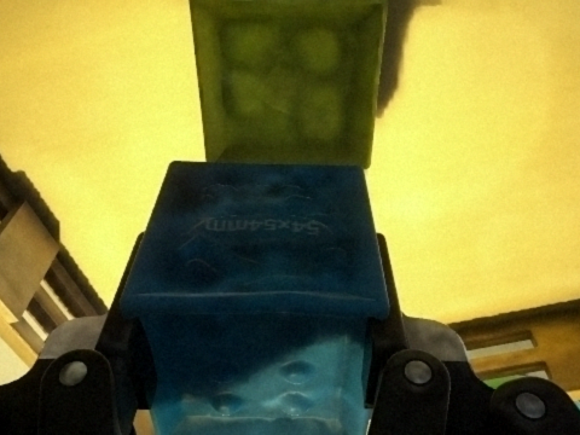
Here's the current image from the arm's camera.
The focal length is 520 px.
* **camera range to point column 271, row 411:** 13.3 centimetres
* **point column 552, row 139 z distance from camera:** 22.3 centimetres
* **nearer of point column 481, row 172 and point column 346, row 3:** point column 346, row 3
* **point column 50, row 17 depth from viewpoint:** 19.5 centimetres
